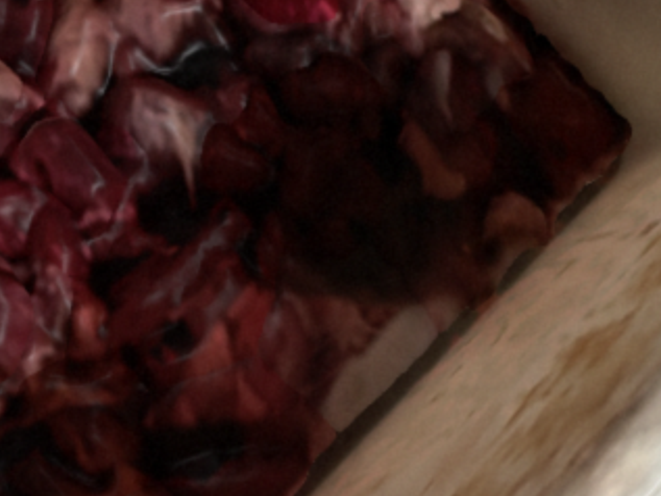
From the camera, how far is pixel 267,484? Round it. Tell me briefly. -> 34cm from the camera.
From the camera, how far is pixel 555,442? Round it. Tell me briefly. -> 21cm from the camera.
From the camera, how far is pixel 40,88? Round it. Tell me briefly. -> 32cm from the camera.
